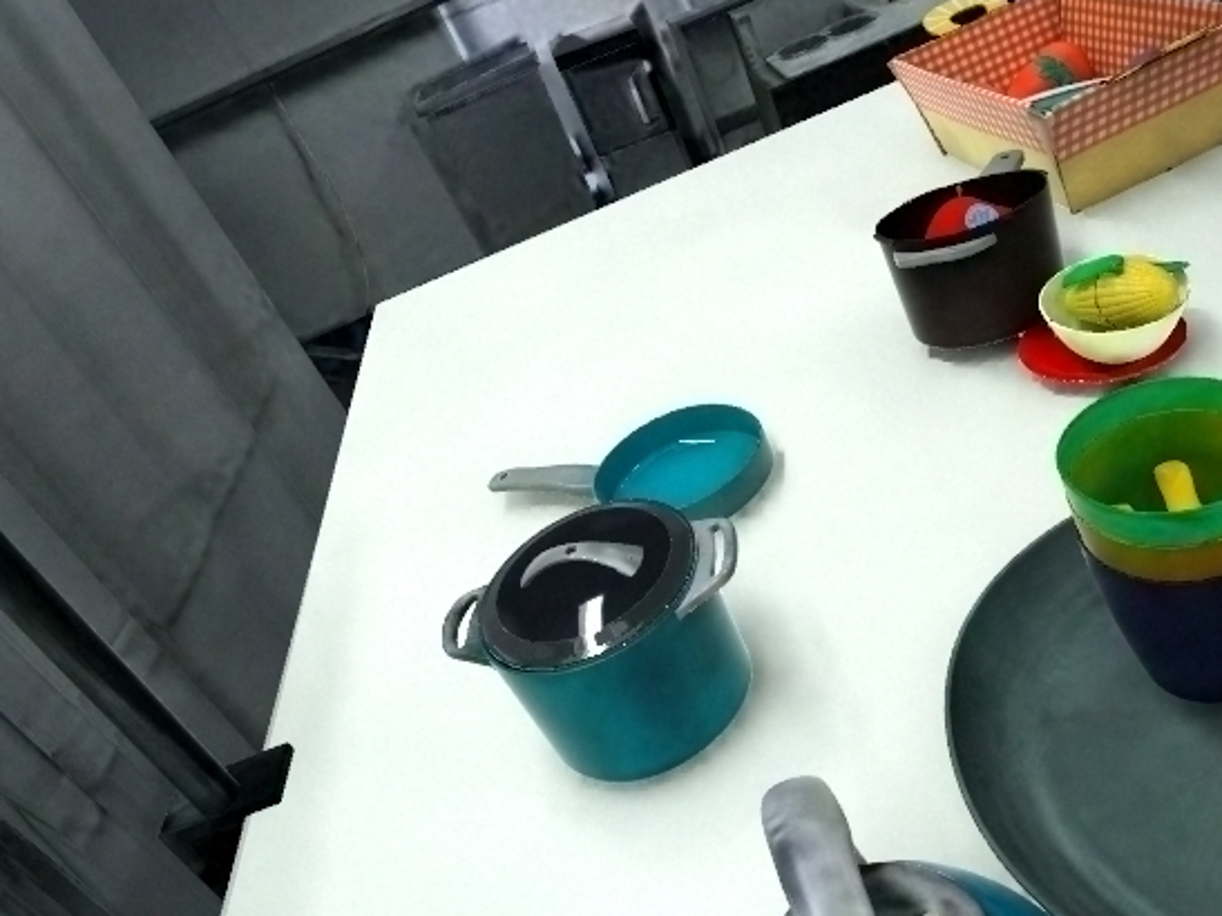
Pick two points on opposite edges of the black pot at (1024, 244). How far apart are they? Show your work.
Physical span ≈ 10.6 cm
Opposite edges: (896, 289), (1056, 224)
Apparent span = √((1056 - 896)² + (289 - 224)²) = 173 px
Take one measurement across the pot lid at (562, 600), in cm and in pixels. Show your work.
Physical span ≈ 10.9 cm
Opposite edges: (487, 646), (690, 524)
Apparent span = √((690 - 487)² + (646 - 524)²) = 237 px
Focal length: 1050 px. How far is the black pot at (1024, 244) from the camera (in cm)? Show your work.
Depth = focal length × physical span / apparent span = 1050 × 10.6 / 173 = 64.3 cm
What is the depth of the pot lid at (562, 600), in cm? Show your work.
Depth = focal length × physical span / apparent span = 1050 × 10.9 / 237 = 48.3 cm
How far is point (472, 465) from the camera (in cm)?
82.4
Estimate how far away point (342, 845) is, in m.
0.537
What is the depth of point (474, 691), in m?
0.599
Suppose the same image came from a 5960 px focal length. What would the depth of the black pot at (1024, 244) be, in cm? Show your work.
Depth = focal length × physical span / apparent span = 5960 × 10.6 / 173 = 365.2 cm
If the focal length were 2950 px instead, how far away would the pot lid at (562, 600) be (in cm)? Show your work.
Depth = focal length × physical span / apparent span = 2950 × 10.9 / 237 = 135.7 cm
